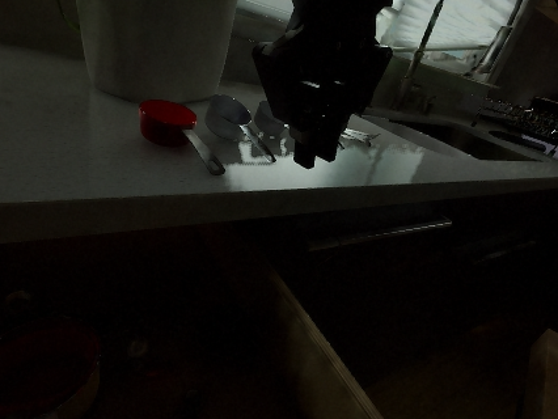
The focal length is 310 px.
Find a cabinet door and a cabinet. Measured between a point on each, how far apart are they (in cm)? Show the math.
Cabinet door: at (477, 288), depth ~ 108.7 cm
Cabinet: at (438, 287), depth ~ 86.0 cm
Difference in the image plane ~ 25.2 cm
Depth difference = 108.7 - 86.0 = 22.7 cm
Straight-line distance = sqrt(difference in the image plane**2 + depth difference**2) = sqrt(25.2**2 + 22.7**2) = 33.9 cm
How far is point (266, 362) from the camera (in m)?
0.336
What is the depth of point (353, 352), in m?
0.802
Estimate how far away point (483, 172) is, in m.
0.646
